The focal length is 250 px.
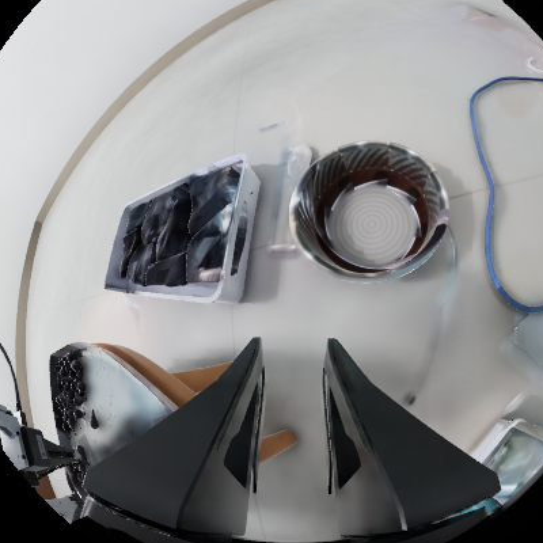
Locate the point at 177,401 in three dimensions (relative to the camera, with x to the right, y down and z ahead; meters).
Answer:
(-0.073, 0.099, 0.163)

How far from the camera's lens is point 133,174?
2.165 feet

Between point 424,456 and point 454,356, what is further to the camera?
point 454,356

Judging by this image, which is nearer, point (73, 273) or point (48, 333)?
point (73, 273)

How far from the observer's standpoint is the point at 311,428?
25.2 centimetres

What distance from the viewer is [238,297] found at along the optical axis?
333mm

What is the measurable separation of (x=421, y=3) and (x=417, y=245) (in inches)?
37.90

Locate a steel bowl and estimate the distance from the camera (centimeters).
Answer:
[369,202], 28.9 centimeters

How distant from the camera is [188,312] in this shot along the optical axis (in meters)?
0.384

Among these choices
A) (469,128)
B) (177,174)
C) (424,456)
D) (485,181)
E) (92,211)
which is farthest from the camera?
(92,211)

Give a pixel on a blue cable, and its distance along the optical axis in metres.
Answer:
(488, 175), 0.212 metres

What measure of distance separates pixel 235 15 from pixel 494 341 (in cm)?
191.4

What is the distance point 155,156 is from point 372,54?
2.107 feet

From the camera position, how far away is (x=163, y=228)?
0.401 m

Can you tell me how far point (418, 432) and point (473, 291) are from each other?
254mm

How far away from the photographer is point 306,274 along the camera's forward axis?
1.011 feet

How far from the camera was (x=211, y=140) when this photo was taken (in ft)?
1.642

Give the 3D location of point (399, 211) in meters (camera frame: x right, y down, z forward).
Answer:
(0.157, -0.073, 0.268)

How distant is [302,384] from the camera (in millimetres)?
273
